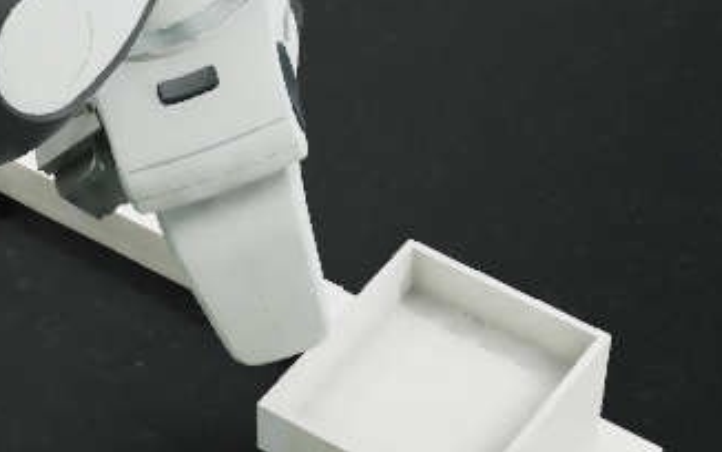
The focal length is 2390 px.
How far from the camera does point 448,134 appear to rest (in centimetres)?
123.3

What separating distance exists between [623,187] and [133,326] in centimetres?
26.0

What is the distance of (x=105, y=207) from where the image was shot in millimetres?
908

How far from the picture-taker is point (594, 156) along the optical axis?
1224mm

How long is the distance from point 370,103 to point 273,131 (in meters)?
0.45

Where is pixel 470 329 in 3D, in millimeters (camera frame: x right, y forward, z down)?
(46, 1007, 43)

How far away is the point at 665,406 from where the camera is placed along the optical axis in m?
1.10

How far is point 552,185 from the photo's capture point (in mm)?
1208

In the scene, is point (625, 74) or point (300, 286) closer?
point (300, 286)

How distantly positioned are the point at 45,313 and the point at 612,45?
13.75 inches

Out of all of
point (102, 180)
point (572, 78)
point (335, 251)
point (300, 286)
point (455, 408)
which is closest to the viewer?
point (300, 286)

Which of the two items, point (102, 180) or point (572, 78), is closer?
point (102, 180)

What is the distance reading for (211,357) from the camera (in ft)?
3.68

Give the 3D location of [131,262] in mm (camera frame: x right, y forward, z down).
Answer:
(-112, 1164, 18)

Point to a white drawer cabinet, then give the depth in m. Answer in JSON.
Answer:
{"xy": [468, 382], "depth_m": 0.986}

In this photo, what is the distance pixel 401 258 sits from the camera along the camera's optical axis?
3.288 feet

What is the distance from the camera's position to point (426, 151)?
1224mm

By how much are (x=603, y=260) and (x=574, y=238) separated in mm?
20
